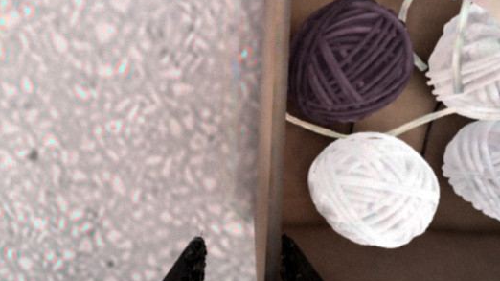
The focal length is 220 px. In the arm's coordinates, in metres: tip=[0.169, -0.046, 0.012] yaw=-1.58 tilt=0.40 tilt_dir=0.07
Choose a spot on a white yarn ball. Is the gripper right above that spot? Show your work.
White yarn ball: pixel (391, 198)
Going straight down, the gripper lands at: (245, 188)
Gap right in the picture ≈ 0.074 m
Gap up in the picture ≈ 0.018 m (measured parallel to the ground, though from here the point appears below the landing spot)
Picture right, in the arm's axes = (cos(yaw), sin(yaw)) = (cos(-1.58), sin(-1.58)) = (-0.009, -1.000)
Picture up, in the arm's axes = (-sin(yaw), cos(yaw)) = (1.000, -0.009)
Move = gap right × picture right + gap up × picture up = 0.074 × (-0.009, -1.000) + 0.018 × (1.000, -0.009) = (0.017, -0.074) m
Target = tip + move = (0.169, -0.046) + (0.017, -0.074) = (0.186, -0.120) m
Distance to move = √(0.017² + (-0.074)²) = 0.076 m
Lined up (within 0.02 m)? 0.076 ≥ 0.02, so no
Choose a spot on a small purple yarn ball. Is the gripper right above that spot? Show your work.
Small purple yarn ball: pixel (376, 58)
Going straight down, the gripper lands at: (245, 188)
Gap right in the picture ≈ 0.063 m
Gap up in the picture ≈ 0.085 m
Picture right, in the arm's axes = (cos(yaw), sin(yaw)) = (cos(-1.58), sin(-1.58)) = (-0.009, -1.000)
Picture up, in the arm's axes = (-sin(yaw), cos(yaw)) = (1.000, -0.009)
Move = gap right × picture right + gap up × picture up = 0.063 × (-0.009, -1.000) + 0.085 × (1.000, -0.009) = (0.084, -0.064) m
Target = tip + move = (0.169, -0.046) + (0.084, -0.064) = (0.253, -0.110) m
Distance to move = √(0.084² + (-0.064)²) = 0.106 m
Lined up (within 0.02 m)? 0.106 ≥ 0.02, so no
